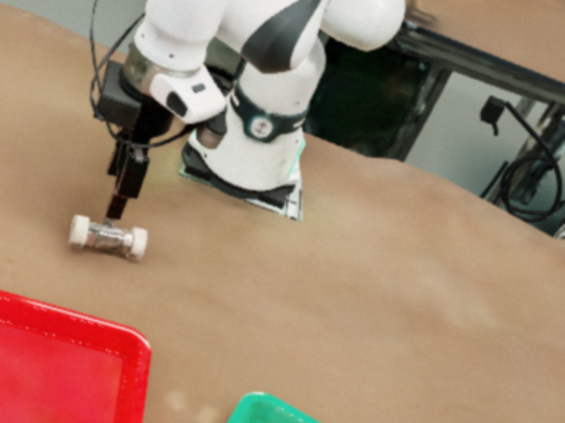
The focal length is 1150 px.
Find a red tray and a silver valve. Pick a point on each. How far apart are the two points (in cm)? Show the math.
Red tray: pixel (19, 380), depth ≈ 138.5 cm
Silver valve: pixel (105, 235), depth ≈ 158.2 cm
Difference in the image plane ≈ 19.7 cm
Depth difference = 158.2 − 138.5 = 19.7 cm
Total distance = √(difference in the image plane² + depth difference²) = √(19.7² + 19.7²) = 27.9 cm
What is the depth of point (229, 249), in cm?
169.9
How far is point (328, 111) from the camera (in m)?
2.800
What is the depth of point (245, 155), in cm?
175.8
